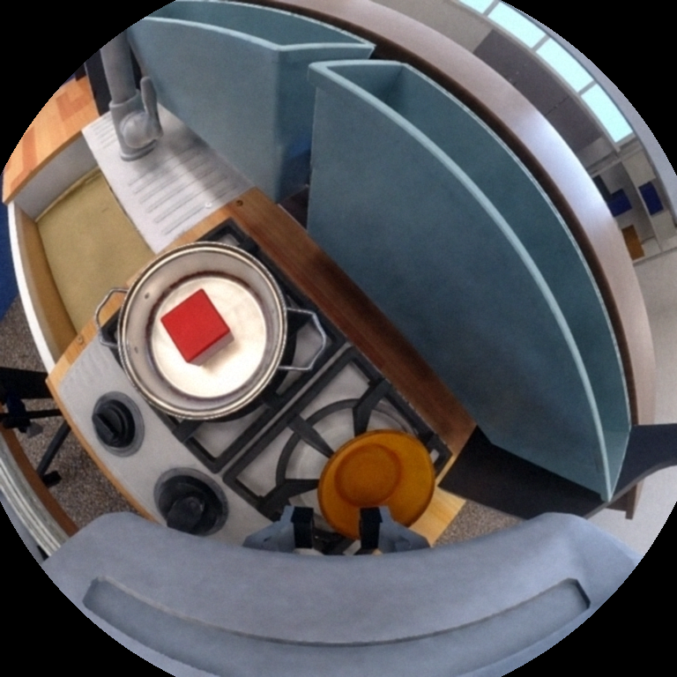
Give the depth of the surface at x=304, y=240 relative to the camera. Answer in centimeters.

21.5 cm

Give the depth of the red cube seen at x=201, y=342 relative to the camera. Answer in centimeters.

11.9 cm

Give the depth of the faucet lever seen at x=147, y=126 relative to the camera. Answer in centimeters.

13.2 cm

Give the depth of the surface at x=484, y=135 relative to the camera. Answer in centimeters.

6.7 cm

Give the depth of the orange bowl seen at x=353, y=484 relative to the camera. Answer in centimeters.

16.0 cm

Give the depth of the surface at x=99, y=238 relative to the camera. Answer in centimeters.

22.9 cm

